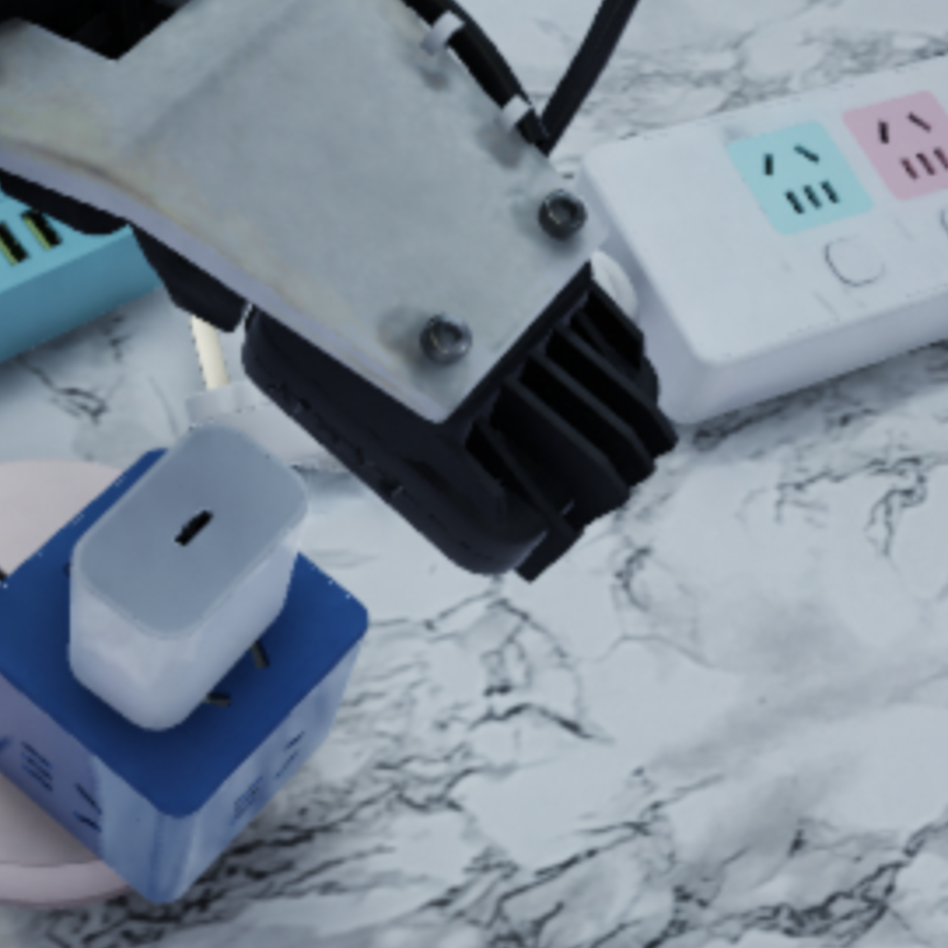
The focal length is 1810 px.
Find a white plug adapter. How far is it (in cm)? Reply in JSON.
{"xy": [134, 596], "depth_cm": 31.0}
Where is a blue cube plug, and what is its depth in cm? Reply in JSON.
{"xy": [50, 722], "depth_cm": 34.5}
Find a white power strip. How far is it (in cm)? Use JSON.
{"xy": [851, 187], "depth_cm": 52.5}
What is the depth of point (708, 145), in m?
0.521
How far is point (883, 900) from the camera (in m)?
0.457
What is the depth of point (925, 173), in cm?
53.4
